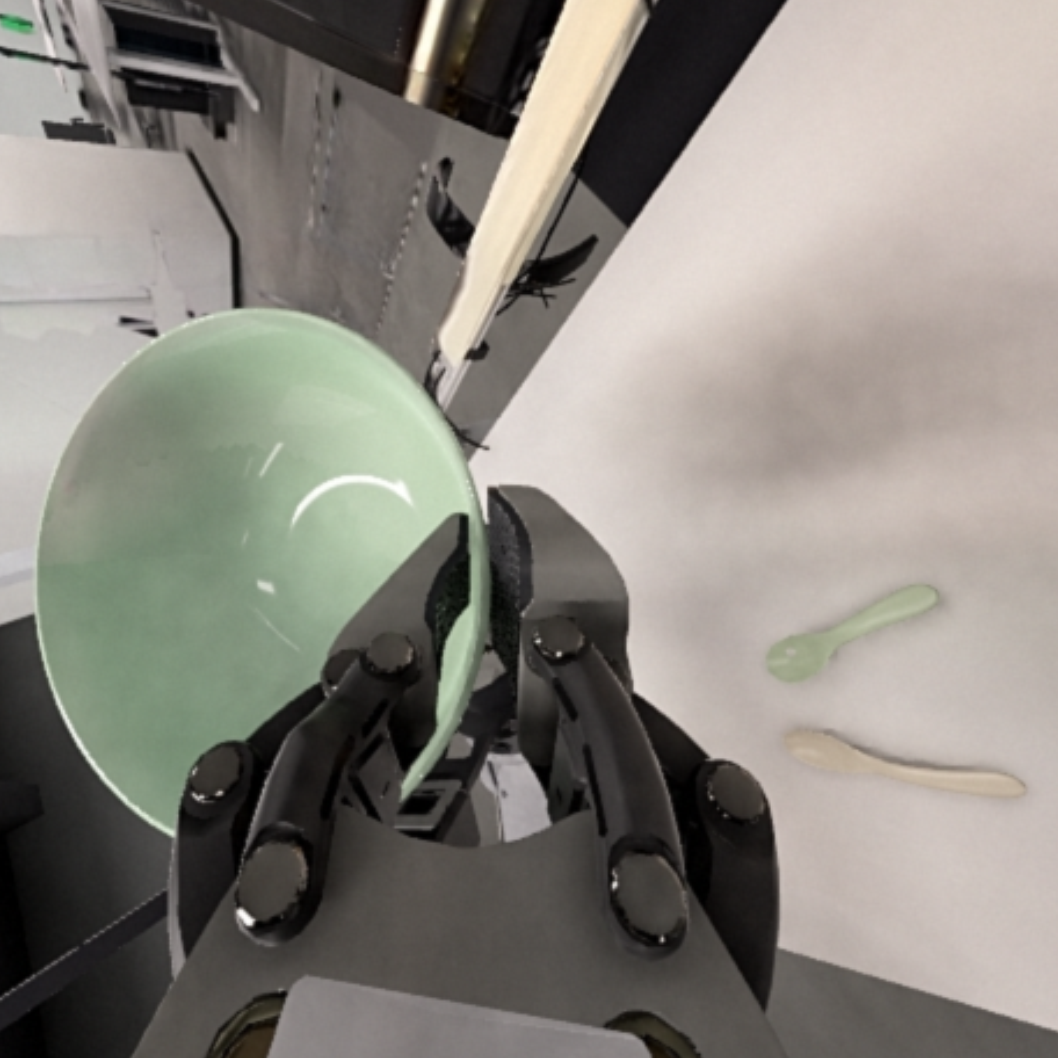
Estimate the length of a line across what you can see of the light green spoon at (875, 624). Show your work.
Real size ≈ 15.7 cm
Opposite edges: (768, 670), (939, 598)
Size in pixels = √((939 − 768)² + (670 − 598)²) = 186 px
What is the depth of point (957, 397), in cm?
30.9
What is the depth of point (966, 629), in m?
0.34
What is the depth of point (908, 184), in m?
0.30
